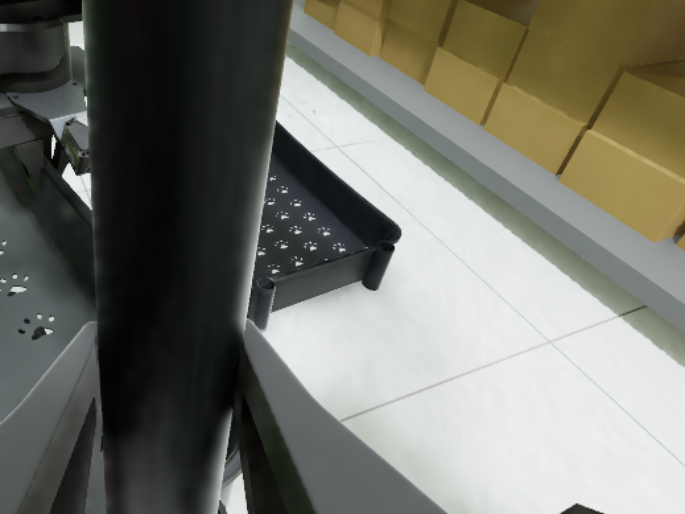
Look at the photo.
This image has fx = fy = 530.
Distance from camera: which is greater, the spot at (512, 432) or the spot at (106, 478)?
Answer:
the spot at (512, 432)
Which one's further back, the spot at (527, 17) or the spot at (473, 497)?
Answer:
the spot at (527, 17)
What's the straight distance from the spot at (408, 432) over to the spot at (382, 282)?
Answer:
278 mm
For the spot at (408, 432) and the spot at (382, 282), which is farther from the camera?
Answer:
the spot at (382, 282)
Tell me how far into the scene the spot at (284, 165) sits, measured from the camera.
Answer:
1159 mm
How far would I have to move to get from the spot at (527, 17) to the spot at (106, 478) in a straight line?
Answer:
1287 mm
